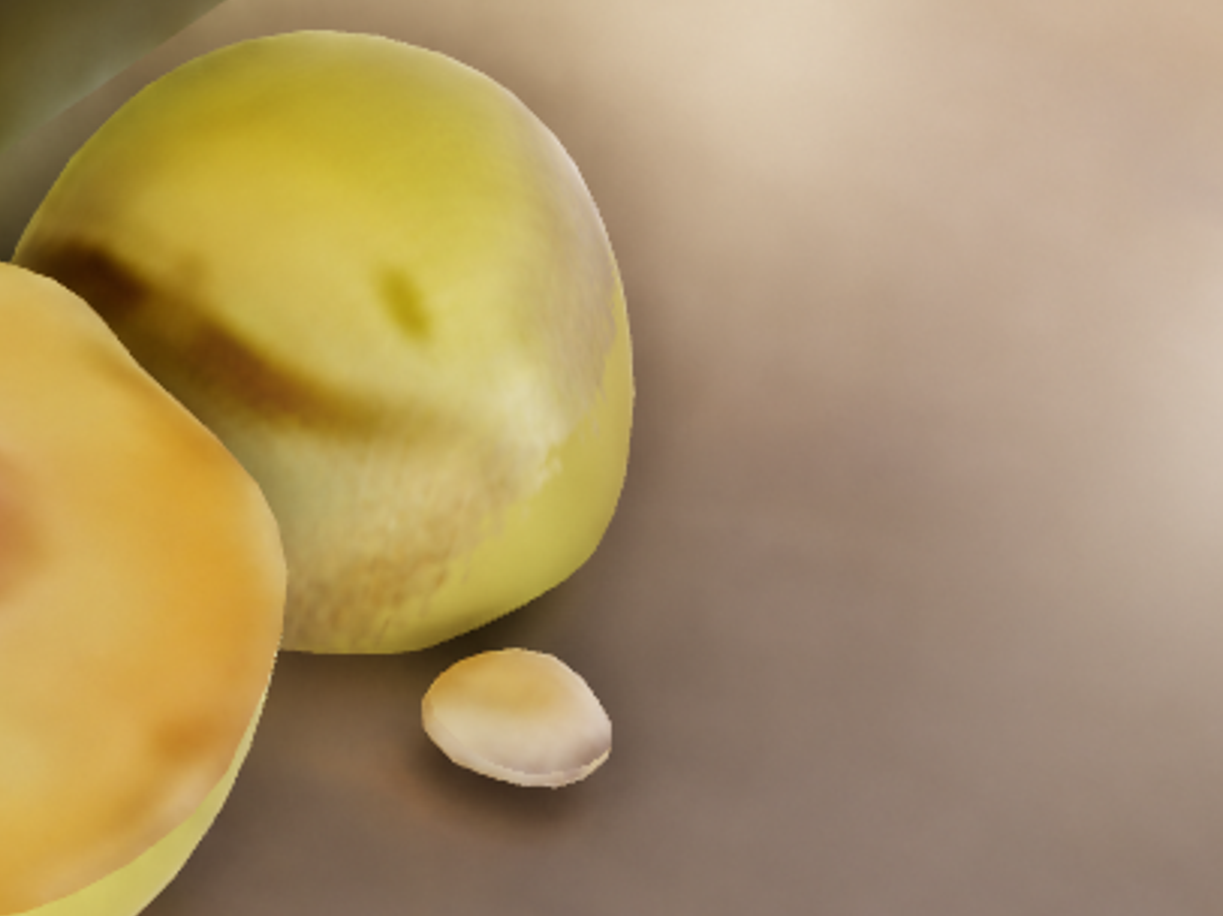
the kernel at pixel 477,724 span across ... 13 mm.
